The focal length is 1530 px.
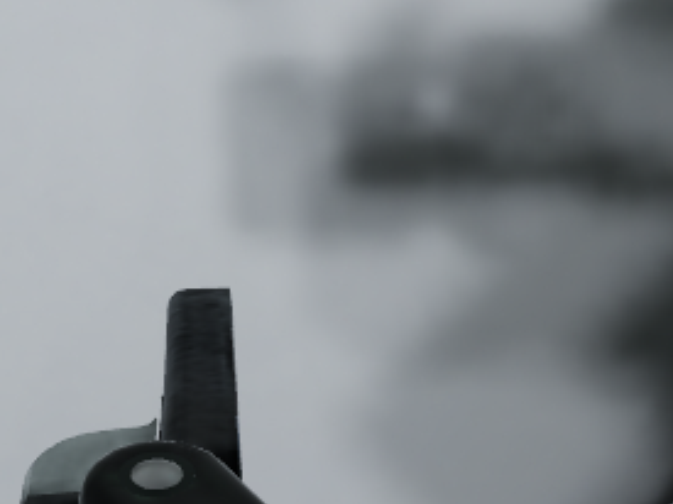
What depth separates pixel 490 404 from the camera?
27.9 cm

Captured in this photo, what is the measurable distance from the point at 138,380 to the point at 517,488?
7.2 centimetres

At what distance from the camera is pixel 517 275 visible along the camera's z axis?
0.270 m

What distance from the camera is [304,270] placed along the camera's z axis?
10.54 inches

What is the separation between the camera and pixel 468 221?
0.266 m

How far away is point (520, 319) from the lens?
0.895 feet

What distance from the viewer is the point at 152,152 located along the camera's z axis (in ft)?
0.848

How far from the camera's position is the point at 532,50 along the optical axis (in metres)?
0.255

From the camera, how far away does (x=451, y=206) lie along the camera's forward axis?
265 millimetres

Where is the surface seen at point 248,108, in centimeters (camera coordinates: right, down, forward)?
(-1.5, -2.4, 25.6)

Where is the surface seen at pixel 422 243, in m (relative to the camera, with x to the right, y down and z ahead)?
(0.015, -0.002, 0.267)

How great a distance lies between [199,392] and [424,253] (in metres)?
0.132

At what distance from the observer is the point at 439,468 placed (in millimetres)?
283

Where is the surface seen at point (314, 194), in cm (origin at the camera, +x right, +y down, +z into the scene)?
(-0.4, -1.0, 26.3)
